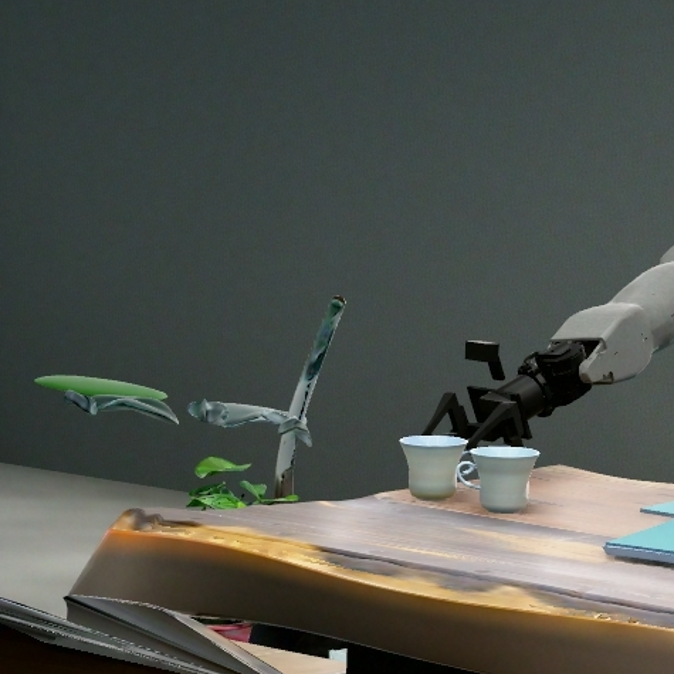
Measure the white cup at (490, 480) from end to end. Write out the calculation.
Actual size ≈ 8.8 cm
Edge pixels: (459, 480), (529, 480)
Apparent size = 529 - 459 = 70 px
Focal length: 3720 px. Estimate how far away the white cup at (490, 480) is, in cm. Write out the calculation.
Distance = focal length × actual size / apparent size = 3720 × 8.8 / 70 = 467.7 cm
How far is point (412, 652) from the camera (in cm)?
415.0
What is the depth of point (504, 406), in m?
4.843
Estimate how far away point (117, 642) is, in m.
3.601
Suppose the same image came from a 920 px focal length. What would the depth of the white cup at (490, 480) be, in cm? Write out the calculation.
Distance = focal length × actual size / apparent size = 920 × 8.8 / 70 = 115.7 cm
